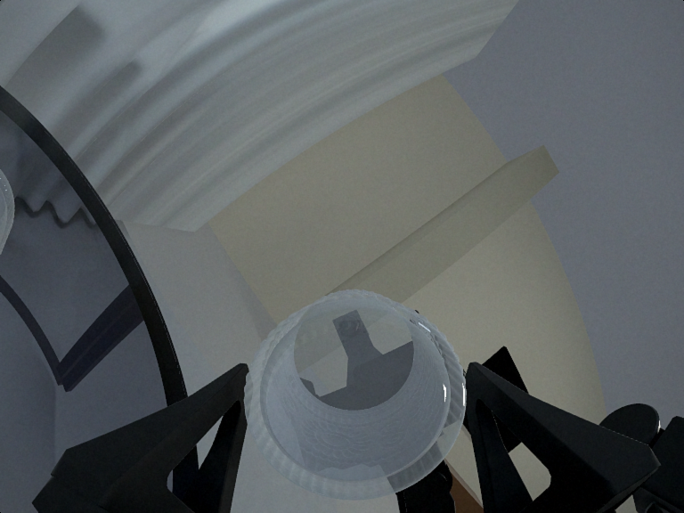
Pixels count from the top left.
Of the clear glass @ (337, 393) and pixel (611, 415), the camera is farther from pixel (611, 415).
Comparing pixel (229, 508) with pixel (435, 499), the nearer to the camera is pixel (229, 508).
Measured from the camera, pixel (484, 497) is 0.069 meters away.
